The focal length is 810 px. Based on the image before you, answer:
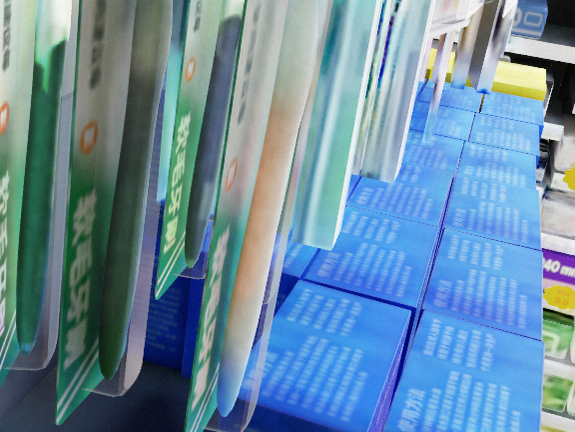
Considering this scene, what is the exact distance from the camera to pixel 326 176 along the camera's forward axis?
0.38 metres

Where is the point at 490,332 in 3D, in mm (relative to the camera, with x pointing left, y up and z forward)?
(-115, -66, 467)

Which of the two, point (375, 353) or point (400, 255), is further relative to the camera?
point (400, 255)

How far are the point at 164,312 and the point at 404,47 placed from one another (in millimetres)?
232

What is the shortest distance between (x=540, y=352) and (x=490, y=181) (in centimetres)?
26.6

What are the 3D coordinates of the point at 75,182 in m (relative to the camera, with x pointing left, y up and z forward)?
(0.057, 0.009, 0.219)

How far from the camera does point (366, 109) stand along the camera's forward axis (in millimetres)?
469

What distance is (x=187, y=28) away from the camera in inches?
10.87

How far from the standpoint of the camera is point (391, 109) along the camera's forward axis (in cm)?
46.5

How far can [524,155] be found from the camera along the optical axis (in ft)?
2.60

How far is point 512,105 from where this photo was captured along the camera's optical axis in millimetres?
961

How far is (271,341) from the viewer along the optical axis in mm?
427

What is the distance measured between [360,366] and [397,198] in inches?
9.41

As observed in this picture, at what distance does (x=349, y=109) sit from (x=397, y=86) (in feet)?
0.34

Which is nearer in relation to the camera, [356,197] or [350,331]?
[350,331]

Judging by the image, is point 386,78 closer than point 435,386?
No

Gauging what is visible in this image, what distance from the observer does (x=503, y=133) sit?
0.85 meters
